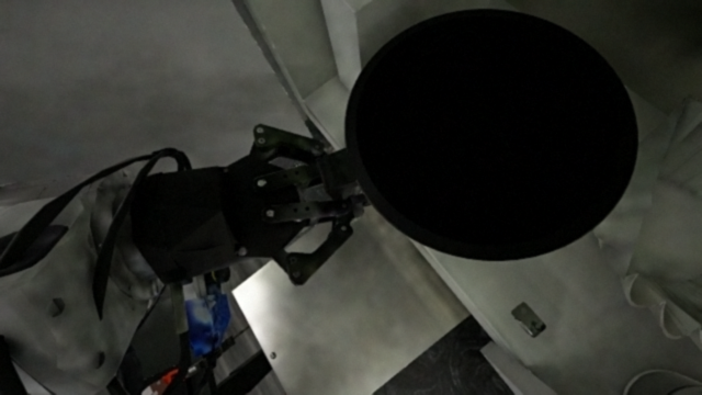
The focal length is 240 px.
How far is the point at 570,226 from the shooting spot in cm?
13.8

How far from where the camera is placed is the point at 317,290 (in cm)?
34.2

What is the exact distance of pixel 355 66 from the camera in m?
0.25

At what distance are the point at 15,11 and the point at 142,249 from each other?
15.2 centimetres

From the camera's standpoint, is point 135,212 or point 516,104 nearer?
point 135,212

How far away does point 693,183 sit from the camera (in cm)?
23.5

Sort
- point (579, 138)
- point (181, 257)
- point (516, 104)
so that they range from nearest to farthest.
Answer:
point (181, 257) < point (579, 138) < point (516, 104)

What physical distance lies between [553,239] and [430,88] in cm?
16.0

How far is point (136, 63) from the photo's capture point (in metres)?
0.18

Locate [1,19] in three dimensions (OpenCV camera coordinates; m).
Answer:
(-0.197, -0.101, 0.136)

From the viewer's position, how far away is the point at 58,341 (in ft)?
0.29

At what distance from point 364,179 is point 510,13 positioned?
0.16m

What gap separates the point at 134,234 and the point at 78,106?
0.15 metres

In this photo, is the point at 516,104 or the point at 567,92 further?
the point at 516,104

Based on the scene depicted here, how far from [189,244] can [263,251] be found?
0.04m

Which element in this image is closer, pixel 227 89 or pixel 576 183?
pixel 576 183

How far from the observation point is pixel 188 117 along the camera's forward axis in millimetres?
247

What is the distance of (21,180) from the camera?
0.715 ft

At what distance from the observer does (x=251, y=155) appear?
0.20 m

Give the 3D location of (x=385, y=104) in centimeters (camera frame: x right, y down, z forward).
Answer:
(3.0, -8.1, 21.0)

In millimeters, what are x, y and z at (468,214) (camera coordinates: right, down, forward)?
(109, 16, 222)

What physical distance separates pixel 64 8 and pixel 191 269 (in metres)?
0.17

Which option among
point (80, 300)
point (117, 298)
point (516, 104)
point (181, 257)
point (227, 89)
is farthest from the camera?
point (227, 89)
